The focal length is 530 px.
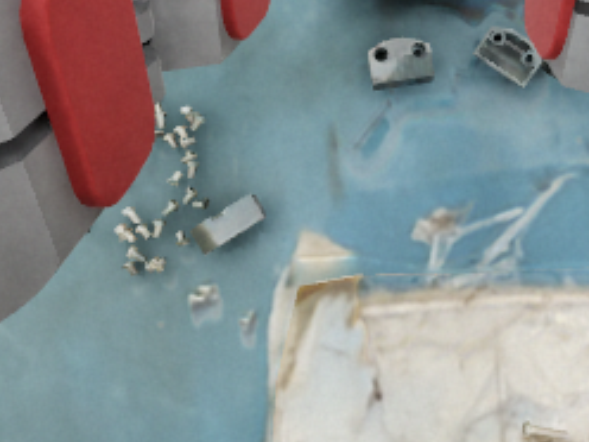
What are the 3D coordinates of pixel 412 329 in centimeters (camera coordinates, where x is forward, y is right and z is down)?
(18.4, 4.1, 3.6)

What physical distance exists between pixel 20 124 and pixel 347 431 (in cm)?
15.3

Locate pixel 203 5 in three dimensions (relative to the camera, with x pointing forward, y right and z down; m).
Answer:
(0.105, -0.018, -0.042)

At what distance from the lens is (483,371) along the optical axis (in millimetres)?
180

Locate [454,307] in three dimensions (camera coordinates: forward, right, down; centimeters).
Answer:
(18.3, 5.6, 3.0)

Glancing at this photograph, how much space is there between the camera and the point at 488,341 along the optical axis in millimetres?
181

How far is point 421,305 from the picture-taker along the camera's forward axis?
18.5 centimetres

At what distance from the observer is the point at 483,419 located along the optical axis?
0.179 meters

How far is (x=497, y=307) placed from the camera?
182 millimetres

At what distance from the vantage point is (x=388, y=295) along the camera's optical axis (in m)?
0.185

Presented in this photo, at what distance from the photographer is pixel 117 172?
0.075 metres

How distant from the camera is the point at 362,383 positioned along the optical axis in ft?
0.603

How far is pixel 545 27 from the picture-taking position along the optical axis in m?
0.103

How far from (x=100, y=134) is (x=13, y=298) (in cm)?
2.0
